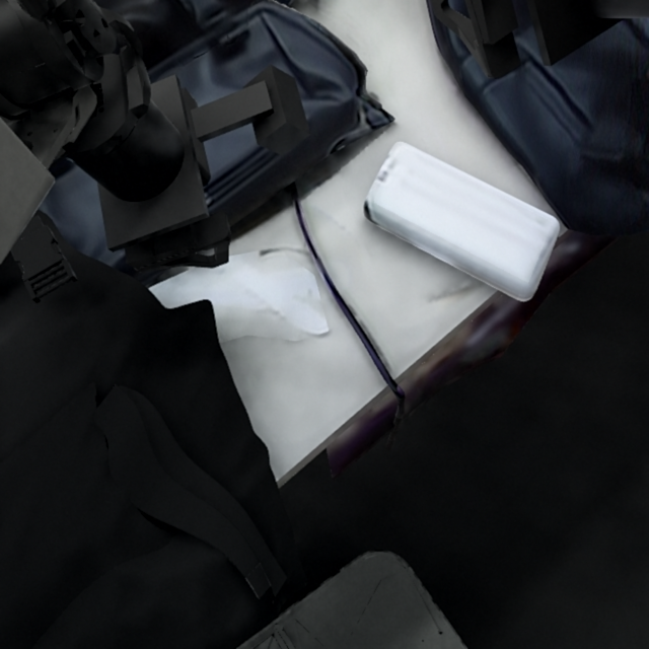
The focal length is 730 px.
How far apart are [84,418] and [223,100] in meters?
0.22

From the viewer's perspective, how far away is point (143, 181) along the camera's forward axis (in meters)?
0.42

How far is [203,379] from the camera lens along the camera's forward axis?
1.667ft

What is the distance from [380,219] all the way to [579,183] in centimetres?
15.8

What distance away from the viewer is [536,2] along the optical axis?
36.3 centimetres

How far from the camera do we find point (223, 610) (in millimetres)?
448

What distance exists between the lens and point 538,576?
119.8 centimetres

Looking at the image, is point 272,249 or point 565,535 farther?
point 565,535

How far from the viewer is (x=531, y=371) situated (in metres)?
1.32

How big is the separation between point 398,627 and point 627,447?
56.9 centimetres

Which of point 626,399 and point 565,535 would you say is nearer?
point 565,535

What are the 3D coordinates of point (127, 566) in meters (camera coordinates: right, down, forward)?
(-0.121, 0.148, 0.445)

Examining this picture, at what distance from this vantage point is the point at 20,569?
442mm

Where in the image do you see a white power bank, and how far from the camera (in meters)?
(482, 241), 0.567 meters

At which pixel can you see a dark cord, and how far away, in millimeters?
(307, 238), 593 millimeters

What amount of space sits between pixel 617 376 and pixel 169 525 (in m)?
1.06

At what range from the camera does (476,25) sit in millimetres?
386

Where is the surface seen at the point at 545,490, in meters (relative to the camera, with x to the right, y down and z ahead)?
(0.377, 0.284, 1.246)

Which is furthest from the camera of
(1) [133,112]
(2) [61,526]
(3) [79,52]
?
(2) [61,526]
